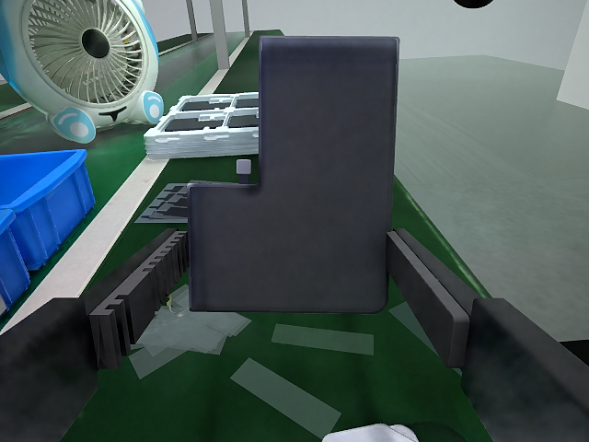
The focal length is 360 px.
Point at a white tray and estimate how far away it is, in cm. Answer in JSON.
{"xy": [158, 133], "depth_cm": 51.8}
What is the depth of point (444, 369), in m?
0.206
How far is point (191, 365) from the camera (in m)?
0.216
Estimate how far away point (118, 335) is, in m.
0.072
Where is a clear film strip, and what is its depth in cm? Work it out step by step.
Location: (287, 404)
Opposite edges: (241, 366), (333, 427)
Size in pixels = sqrt((333 - 241)**2 + (427 - 366)**2) = 110 px
Actual size ~ 6.1 cm
Depth = focal length * actual size / size in pixels = 360 * 6.1 / 110 = 20.0 cm
